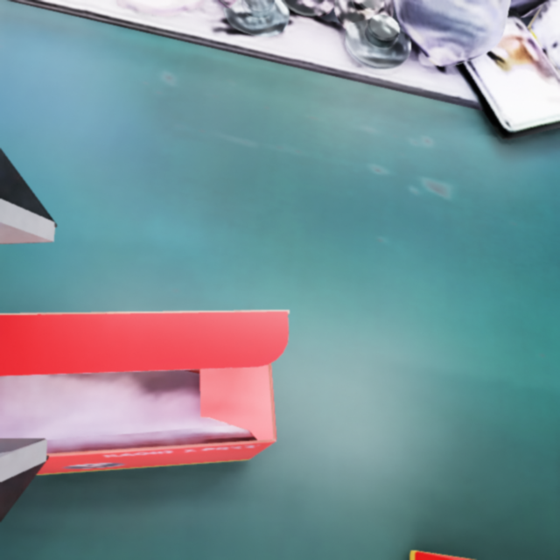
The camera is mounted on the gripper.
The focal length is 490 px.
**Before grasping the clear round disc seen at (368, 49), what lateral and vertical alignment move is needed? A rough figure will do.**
Right by 13 centimetres; up by 22 centimetres

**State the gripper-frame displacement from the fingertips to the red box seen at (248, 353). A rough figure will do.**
Right by 7 centimetres; down by 0 centimetres; forward by 1 centimetre

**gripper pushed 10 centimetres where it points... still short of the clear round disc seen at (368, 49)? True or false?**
True

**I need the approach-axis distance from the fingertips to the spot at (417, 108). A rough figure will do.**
23 centimetres

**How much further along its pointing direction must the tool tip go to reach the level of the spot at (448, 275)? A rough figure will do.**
19 centimetres

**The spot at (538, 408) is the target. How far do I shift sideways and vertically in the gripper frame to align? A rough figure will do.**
Right by 23 centimetres; down by 4 centimetres

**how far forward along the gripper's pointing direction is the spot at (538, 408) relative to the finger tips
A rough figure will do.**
17 centimetres

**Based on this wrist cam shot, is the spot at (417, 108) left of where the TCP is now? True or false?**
False

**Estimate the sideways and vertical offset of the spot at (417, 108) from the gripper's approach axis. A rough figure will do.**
Right by 17 centimetres; up by 18 centimetres

